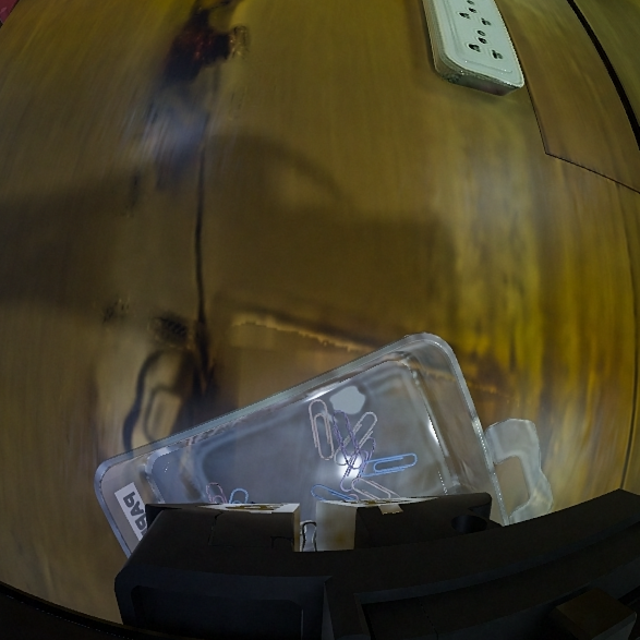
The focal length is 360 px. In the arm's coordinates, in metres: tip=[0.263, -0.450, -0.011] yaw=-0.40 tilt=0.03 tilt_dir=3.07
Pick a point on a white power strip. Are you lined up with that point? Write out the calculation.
White power strip: pixel (461, 25)
Going straight down, the gripper lands at: (307, 477)
Gap right in the image ≈ 0.107 m
Gap up in the image ≈ 0.272 m
Image right, in the arm's axes = (cos(yaw), sin(yaw)) = (cos(-0.40), sin(-0.40)) = (0.921, -0.389)
Image up, in the arm's axes = (-sin(yaw), cos(yaw)) = (0.389, 0.921)
Move = gap right * image right + gap up * image up = 0.107 * (0.921, -0.389) + 0.272 * (0.389, 0.921) = (0.204, 0.209) m
New position = tip + move = (0.263, -0.450) + (0.204, 0.209) = (0.467, -0.241) m
Distance to move = sqrt(0.204^2 + 0.209^2) = 0.292 m
Lined up (within 0.02 m)? 0.292 >= 0.02, so no
